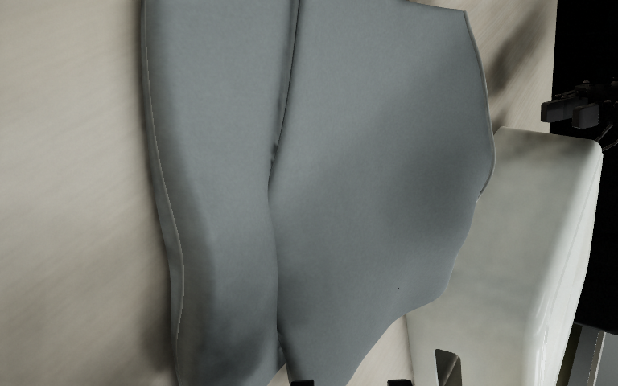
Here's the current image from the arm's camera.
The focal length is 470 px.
Give the depth of point <171, 0> relative to the camera. Use millimetres. Answer: Point <171, 0> has a depth from the camera of 136 millimeters.
Point <273, 248> is how far from the camera in millimetres? Answer: Point <273, 248> has a depth from the camera of 187 millimeters.
Checking: how far is point <356, 149> from my camera right now in millimetres? Answer: The distance between the camera and point <356, 149> comes out to 222 millimeters.
Find the real distance, not the image one, between point <88, 253> and point <171, 0>. Use millimetres. Answer: distance from point <88, 253> to point <171, 0> is roughly 79 millimeters
Which object, point <397, 15> or point <306, 219>, has more distance to the camera? Answer: In this photo, of point <397, 15> and point <306, 219>, the more distant one is point <397, 15>.
